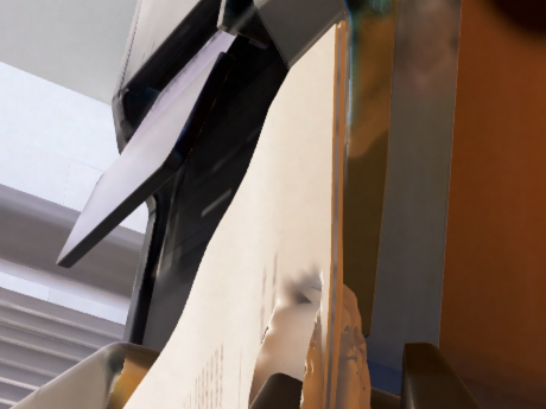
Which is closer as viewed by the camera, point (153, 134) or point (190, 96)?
point (190, 96)

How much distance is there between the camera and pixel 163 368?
239 mm

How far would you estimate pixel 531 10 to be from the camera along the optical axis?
2.651ft

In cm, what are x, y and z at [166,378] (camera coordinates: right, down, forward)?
(-2.3, 3.8, 23.1)

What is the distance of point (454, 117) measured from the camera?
0.709 m

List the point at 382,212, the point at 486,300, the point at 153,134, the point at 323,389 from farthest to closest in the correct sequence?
the point at 153,134 → the point at 486,300 → the point at 382,212 → the point at 323,389

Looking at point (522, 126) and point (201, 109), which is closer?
point (201, 109)

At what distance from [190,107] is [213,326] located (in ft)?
1.823

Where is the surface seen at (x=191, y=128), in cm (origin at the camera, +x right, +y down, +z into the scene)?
(-5.3, -4.9, 69.2)

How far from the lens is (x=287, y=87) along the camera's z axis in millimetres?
115

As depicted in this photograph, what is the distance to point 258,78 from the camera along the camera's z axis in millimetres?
864

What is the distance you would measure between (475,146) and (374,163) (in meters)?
0.110

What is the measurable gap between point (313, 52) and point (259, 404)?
0.037 metres

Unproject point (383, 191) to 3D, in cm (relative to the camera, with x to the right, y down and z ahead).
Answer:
(6.8, -0.8, 64.4)

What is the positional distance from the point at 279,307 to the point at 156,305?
0.800m

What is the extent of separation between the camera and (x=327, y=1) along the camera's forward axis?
2.311 feet

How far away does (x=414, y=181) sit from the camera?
670mm

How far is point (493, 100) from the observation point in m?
0.751

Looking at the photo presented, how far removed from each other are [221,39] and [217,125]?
0.377 feet

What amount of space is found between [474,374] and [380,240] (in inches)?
4.29

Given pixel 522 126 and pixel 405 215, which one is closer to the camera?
pixel 405 215

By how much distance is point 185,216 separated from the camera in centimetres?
90.5

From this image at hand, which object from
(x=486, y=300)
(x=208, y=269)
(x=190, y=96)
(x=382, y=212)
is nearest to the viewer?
(x=208, y=269)
